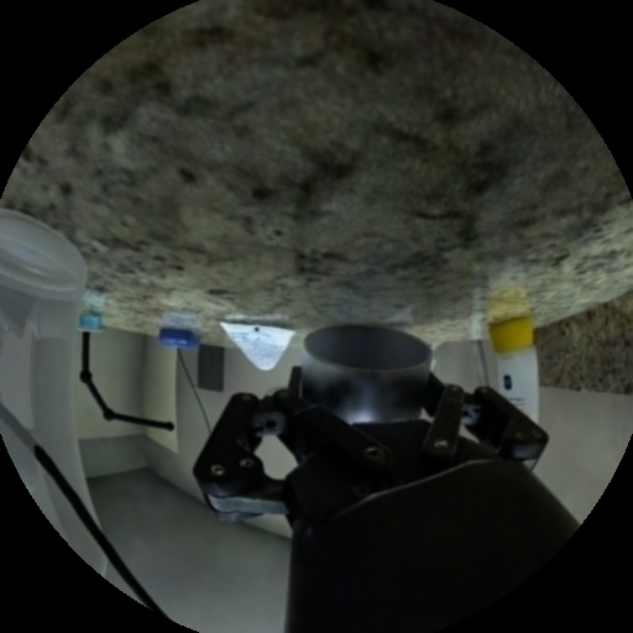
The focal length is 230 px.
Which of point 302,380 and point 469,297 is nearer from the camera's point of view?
point 469,297

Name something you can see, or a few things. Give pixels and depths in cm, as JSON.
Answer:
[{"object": "blue floss box", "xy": [182, 338], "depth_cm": 21.5}]

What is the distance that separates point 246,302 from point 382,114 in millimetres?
107

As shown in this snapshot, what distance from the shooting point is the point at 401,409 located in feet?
0.347

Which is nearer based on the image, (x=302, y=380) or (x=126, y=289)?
(x=126, y=289)

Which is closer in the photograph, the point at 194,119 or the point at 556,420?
the point at 194,119

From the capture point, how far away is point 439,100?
0.018 meters

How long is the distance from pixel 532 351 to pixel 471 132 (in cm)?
19.1

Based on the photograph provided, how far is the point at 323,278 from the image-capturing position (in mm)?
85

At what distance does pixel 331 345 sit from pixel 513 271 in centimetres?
13.1

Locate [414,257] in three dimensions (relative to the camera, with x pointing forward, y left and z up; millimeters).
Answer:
(65, -30, 18)

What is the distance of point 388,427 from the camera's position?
86 millimetres

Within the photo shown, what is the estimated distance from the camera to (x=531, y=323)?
13.1 centimetres

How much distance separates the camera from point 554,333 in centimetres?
16.6

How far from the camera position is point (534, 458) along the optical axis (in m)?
0.054

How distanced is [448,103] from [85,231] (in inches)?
3.43

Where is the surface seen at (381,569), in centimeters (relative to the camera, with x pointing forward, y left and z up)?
(1.9, -1.0, -3.8)

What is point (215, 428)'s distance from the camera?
0.078 meters
